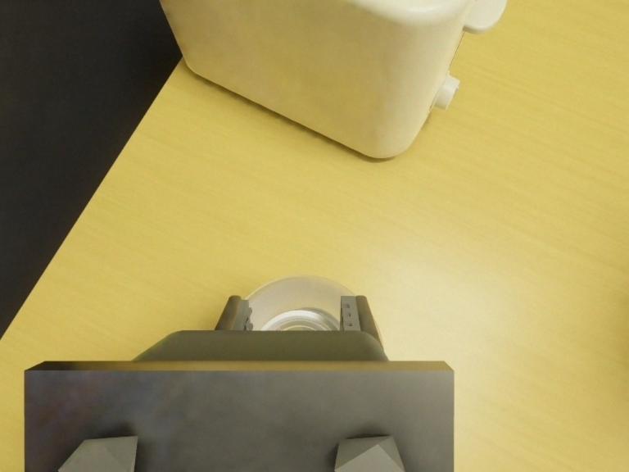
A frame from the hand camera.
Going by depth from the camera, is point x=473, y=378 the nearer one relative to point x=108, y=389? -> no
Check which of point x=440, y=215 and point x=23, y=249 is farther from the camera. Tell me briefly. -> Looks like point x=23, y=249.
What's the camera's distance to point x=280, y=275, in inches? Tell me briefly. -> Roughly 13.4 inches.
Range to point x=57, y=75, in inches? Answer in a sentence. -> That's 14.6 inches.
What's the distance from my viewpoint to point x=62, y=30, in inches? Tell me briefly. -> Roughly 14.1 inches from the viewpoint.
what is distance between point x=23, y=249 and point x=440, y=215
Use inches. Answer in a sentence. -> It comes to 16.2 inches.
